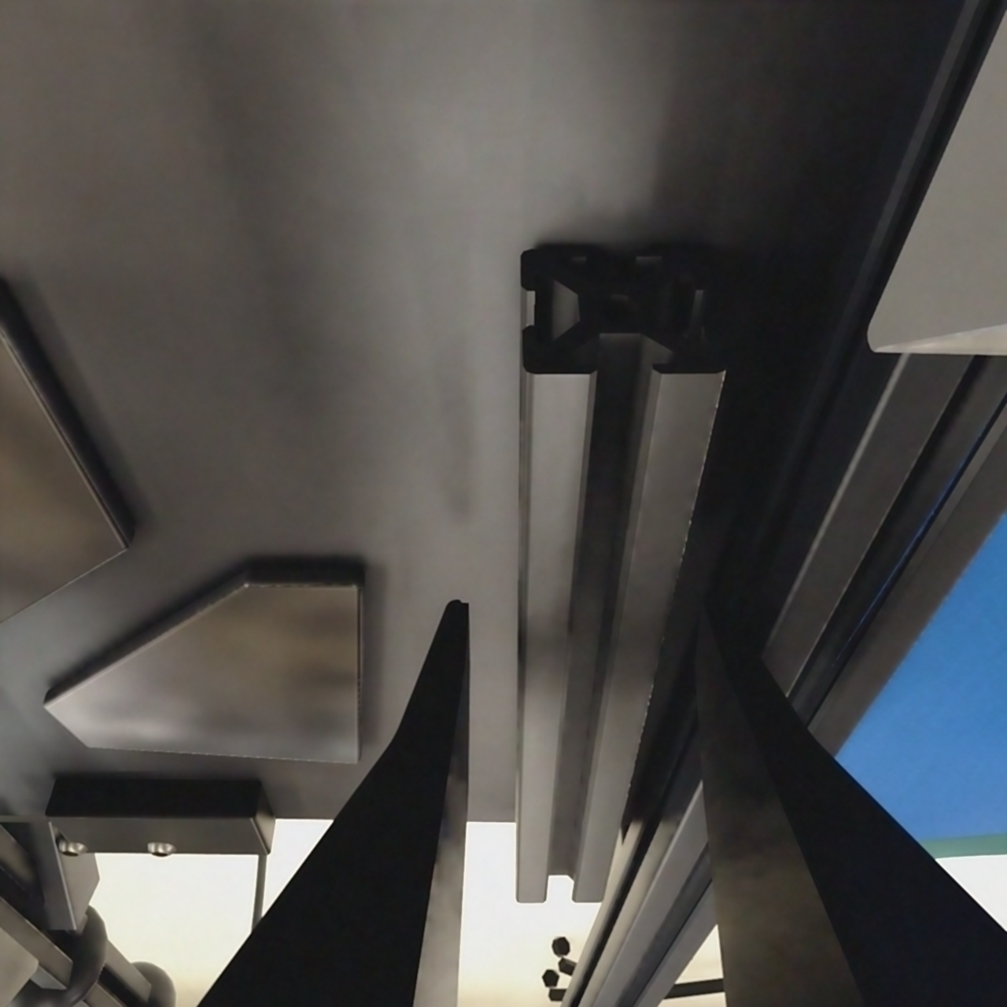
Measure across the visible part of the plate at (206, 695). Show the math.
Actual size ≈ 4.8 cm
Edge pixels: (96, 660), (363, 665)
Size in the image = √((363 − 96)² + (665 − 660)²) = 267 px
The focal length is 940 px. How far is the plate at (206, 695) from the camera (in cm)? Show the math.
Depth = focal length × actual size / size in the image = 940 × 4.8 / 267 = 16.9 cm
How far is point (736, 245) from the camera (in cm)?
10.3
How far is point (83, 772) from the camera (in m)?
0.208
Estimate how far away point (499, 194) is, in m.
0.098
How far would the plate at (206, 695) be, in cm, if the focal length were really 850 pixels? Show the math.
Depth = focal length × actual size / size in the image = 850 × 4.8 / 267 = 15.3 cm
